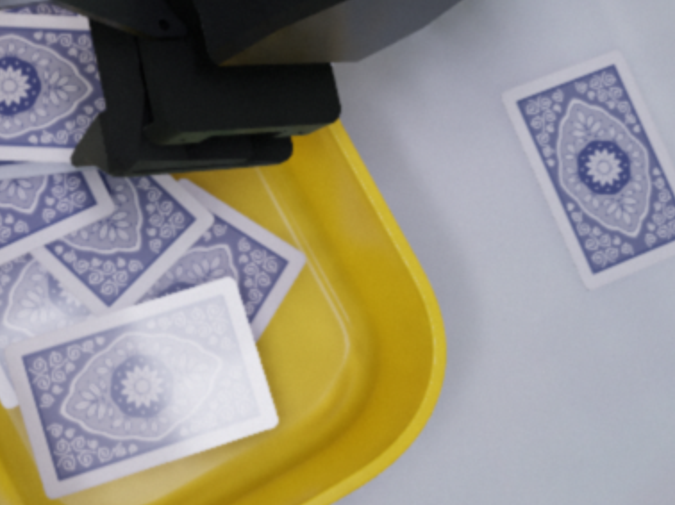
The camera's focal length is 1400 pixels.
### Distance of the blue backed playing card seen at (599, 198) from the lens?
56.1 centimeters.

### Distance of the spot at (293, 232) from the lens?
53.1 centimeters.

### Distance of the spot at (477, 31) from the lens?
56.5 centimeters.

### Distance of the spot at (238, 215) from the lens?
52.4 centimeters.

### Distance of the spot at (527, 275) from the lens?
55.1 centimeters.

### Distance of the spot at (13, 193) from the lens?
50.7 centimeters.

### what is distance of the spot at (581, 482) to the camera
54.0 centimeters.

